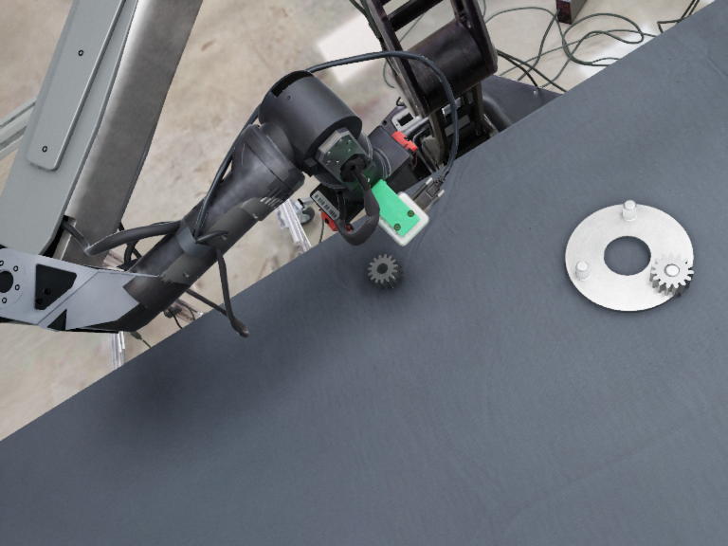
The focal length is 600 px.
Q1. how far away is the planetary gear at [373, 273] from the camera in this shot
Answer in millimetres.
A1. 798 millimeters

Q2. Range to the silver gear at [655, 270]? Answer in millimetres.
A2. 660 millimeters

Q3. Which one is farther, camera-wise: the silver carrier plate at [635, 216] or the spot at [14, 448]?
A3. The spot at [14, 448]

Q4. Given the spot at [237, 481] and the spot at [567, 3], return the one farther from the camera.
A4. The spot at [567, 3]

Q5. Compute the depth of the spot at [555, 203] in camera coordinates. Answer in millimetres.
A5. 770 millimeters

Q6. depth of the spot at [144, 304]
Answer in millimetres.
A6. 484 millimeters

